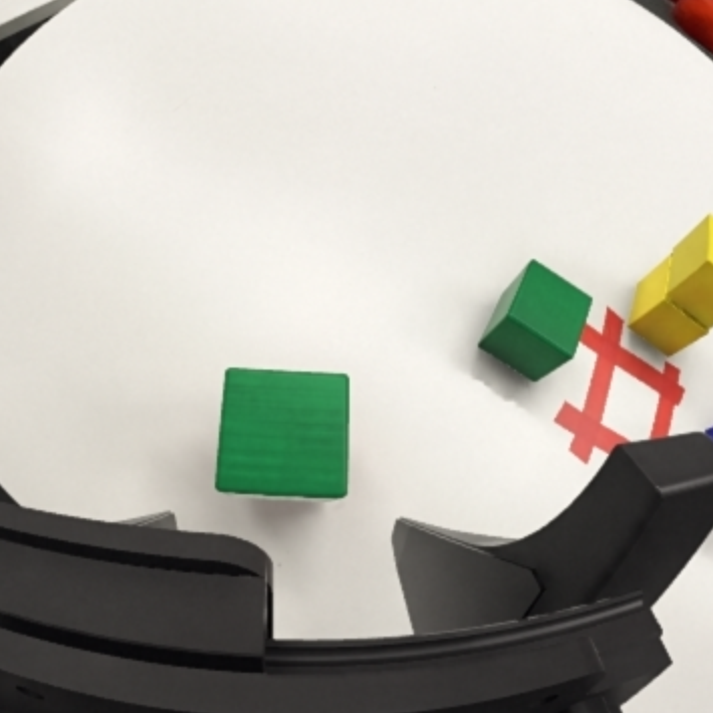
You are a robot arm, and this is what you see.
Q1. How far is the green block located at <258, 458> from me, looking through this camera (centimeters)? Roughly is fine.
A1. 17 centimetres

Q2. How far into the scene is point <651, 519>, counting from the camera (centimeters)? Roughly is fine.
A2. 5 centimetres

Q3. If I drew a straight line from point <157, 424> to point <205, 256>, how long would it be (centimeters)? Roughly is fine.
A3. 12 centimetres

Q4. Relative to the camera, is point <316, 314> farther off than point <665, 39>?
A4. no

